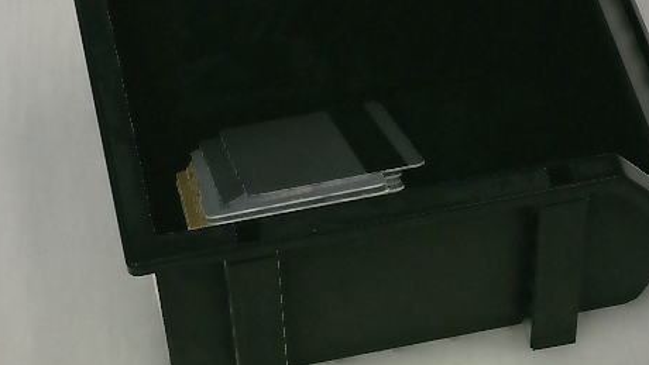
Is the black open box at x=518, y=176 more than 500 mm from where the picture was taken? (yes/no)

yes

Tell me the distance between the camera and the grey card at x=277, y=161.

It's about 708 mm away.

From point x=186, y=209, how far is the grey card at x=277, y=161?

They're about 33 mm apart.

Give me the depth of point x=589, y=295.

Roughly 701 mm.

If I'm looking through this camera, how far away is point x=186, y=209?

Roughly 697 mm from the viewpoint.

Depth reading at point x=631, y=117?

Point x=631, y=117 sits about 707 mm away.

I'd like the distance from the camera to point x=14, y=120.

Its depth is about 769 mm.

